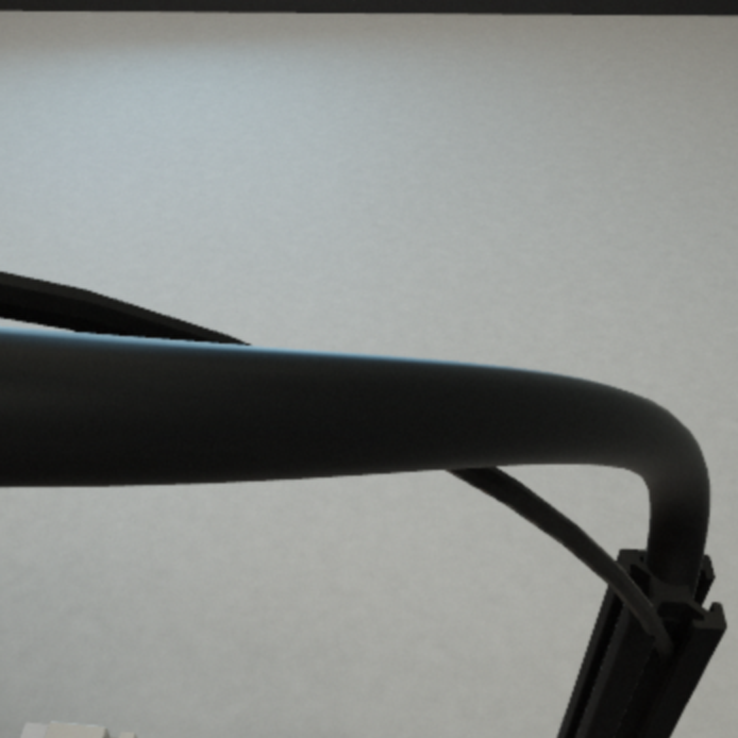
does point <418, 385> sit closer to the lens than point <650, 586> does
Answer:
yes
Report the depth value at point <6, 284>. Measure in inches.
Answer:
3.0 inches
Which sits closer to the camera, point <76, 727> or point <78, 325>, in this frame?
Answer:
point <78, 325>
Camera distance of point <593, 667>? Measure in inches.
Answer:
9.1 inches
Give me the range from the camera to point <687, 689>. Measure in inches.
Answer:
8.3 inches
Measure how far point <6, 284> and point <78, 325> are from each other. Measure in inches.
Answer:
0.3 inches
